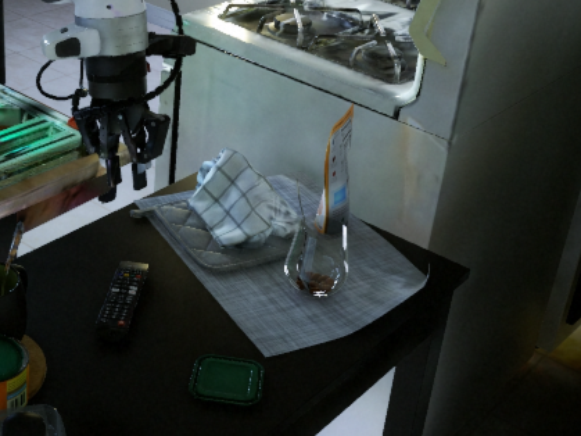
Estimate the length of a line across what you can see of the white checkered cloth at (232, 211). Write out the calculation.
Physical size ~ 12.1 cm
Edge pixels: (210, 231), (268, 181)
Size in pixels = sqrt((268 - 210)**2 + (231 - 181)**2) = 77 px
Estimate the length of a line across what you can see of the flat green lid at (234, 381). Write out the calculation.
Physical size ~ 9.2 cm
Edge pixels: (191, 375), (263, 385)
Size in pixels = sqrt((263 - 191)**2 + (385 - 375)**2) = 73 px
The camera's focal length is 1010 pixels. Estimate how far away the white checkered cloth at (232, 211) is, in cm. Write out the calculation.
Depth = focal length * physical size / size in pixels = 1010 * 12.1 / 77 = 158.7 cm
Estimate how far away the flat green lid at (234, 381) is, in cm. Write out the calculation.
Depth = focal length * physical size / size in pixels = 1010 * 9.2 / 73 = 127.3 cm
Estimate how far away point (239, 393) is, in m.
1.26
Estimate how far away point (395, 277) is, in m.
1.53
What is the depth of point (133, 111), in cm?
125.3
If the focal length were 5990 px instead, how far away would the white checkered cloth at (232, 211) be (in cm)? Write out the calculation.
Depth = focal length * physical size / size in pixels = 5990 * 12.1 / 77 = 941.3 cm
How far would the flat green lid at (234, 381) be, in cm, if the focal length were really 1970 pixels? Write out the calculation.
Depth = focal length * physical size / size in pixels = 1970 * 9.2 / 73 = 248.3 cm
